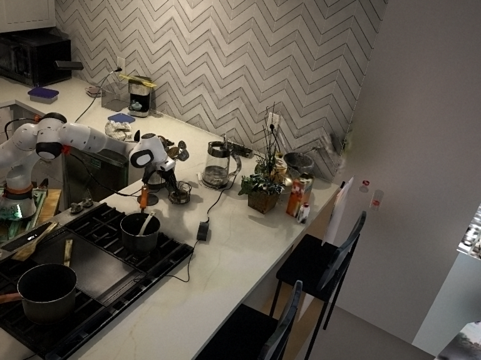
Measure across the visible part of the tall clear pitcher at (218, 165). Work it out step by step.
True size ≈ 24.3 cm
Edge pixels: (207, 144), (227, 181)
Size in the image = sqrt((227 - 207)^2 + (181 - 144)^2) = 42 px
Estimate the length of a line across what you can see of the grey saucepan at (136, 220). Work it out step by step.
True size ≈ 15.8 cm
Edge pixels: (121, 222), (157, 218)
Size in the image = sqrt((157 - 121)^2 + (222 - 218)^2) = 36 px
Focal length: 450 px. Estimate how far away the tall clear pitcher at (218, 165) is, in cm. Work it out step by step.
Depth = focal length * true size / size in the image = 450 * 24.3 / 42 = 260.4 cm
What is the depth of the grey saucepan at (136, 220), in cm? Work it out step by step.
Depth = focal length * true size / size in the image = 450 * 15.8 / 36 = 197.5 cm
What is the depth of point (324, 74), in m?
2.61
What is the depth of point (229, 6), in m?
2.75
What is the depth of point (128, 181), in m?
2.91
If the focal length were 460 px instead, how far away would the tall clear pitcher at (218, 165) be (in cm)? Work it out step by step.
Depth = focal length * true size / size in the image = 460 * 24.3 / 42 = 266.1 cm
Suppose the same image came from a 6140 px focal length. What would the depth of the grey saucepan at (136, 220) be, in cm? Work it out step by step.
Depth = focal length * true size / size in the image = 6140 * 15.8 / 36 = 2694.8 cm
